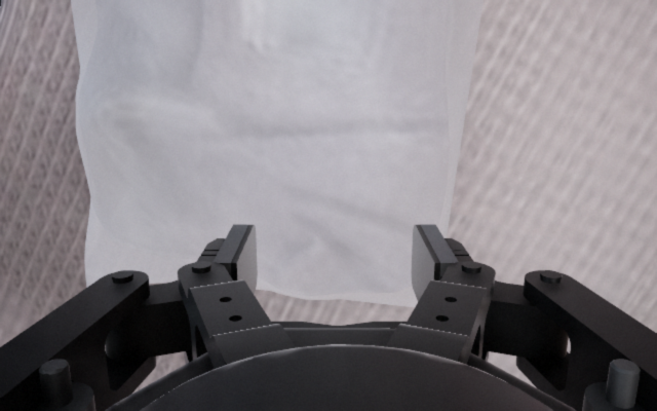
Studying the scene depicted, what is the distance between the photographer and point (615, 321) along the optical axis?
4.80 inches

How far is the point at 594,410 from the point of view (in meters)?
0.10

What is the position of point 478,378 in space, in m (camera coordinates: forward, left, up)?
(0.061, -0.016, -0.018)

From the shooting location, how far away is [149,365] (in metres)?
0.15

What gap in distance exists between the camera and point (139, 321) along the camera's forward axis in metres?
0.14

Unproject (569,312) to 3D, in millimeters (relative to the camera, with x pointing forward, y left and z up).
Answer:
(125, -52, -23)

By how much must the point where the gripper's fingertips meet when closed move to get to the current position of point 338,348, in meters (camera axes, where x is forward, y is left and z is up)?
(-0.130, 0.001, 0.001)

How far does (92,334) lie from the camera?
12.1 centimetres

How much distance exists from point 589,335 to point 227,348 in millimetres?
74

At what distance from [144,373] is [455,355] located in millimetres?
84

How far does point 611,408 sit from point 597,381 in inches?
0.47

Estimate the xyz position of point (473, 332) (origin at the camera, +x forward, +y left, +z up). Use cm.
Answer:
(11.1, -2.8, -2.4)

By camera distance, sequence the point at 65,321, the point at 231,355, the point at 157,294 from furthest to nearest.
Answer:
the point at 157,294
the point at 65,321
the point at 231,355

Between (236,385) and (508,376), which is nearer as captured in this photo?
(236,385)

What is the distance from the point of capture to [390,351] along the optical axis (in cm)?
6.1

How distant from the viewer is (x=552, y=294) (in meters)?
0.13

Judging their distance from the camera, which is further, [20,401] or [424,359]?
[20,401]

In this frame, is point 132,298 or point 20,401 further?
point 132,298

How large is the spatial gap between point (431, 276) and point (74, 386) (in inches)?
3.64

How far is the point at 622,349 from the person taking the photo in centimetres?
11.1

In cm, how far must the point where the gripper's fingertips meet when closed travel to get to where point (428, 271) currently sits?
3.7

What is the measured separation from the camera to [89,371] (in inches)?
4.74

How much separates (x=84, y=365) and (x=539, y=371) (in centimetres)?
10.2

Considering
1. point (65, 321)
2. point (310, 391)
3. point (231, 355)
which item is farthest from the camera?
point (65, 321)

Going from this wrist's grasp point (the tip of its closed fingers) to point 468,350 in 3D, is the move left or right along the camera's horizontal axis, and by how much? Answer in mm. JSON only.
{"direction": "right", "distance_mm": 24}

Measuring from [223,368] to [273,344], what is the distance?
0.117 ft
